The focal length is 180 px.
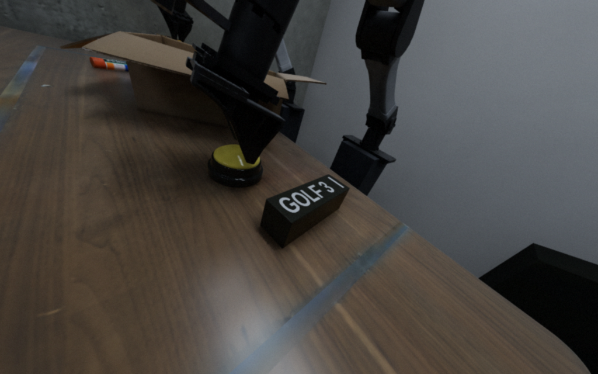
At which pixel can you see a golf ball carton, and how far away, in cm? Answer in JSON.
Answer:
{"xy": [295, 218], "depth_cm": 19.1}

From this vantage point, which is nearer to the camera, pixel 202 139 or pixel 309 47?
pixel 202 139

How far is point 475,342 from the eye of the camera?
0.602 feet

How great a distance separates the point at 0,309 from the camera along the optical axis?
0.114m

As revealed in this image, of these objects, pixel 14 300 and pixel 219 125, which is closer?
pixel 14 300

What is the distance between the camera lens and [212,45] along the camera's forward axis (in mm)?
1001

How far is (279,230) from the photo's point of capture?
0.202 metres

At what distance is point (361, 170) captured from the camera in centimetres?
61.9

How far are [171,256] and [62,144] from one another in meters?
0.251

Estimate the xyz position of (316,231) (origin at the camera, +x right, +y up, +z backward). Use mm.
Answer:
(24, -61, -247)

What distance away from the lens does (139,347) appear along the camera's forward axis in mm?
118

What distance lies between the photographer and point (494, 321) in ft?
0.689

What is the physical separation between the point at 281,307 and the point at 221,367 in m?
0.055

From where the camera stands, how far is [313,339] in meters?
0.148

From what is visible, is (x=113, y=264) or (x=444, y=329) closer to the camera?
(x=113, y=264)

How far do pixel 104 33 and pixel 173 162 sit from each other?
3.259ft

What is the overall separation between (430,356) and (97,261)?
30.0cm

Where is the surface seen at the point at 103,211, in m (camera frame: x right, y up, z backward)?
(-0.202, -0.026, -0.185)
